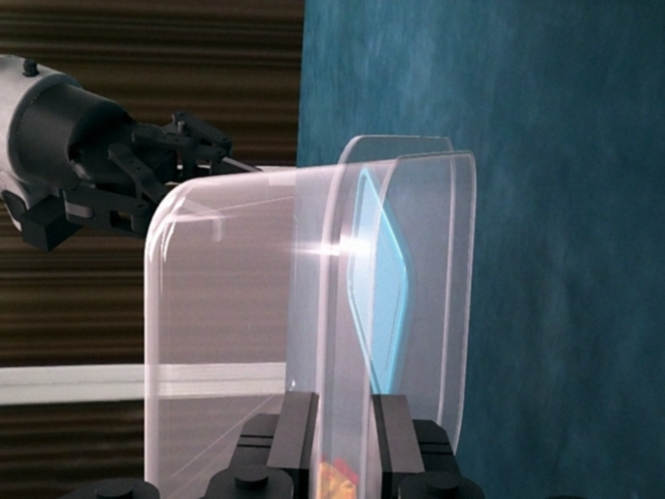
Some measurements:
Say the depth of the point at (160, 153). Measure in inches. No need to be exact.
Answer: Around 23 in.
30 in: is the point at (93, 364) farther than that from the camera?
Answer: Yes
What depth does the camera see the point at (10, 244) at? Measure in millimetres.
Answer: Somewhere near 1315 mm.
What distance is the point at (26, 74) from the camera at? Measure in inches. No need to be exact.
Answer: 23 in or so.
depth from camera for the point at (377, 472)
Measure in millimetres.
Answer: Approximately 130 mm.
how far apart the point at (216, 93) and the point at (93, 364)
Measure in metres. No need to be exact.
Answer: About 0.55 m, straight-line.
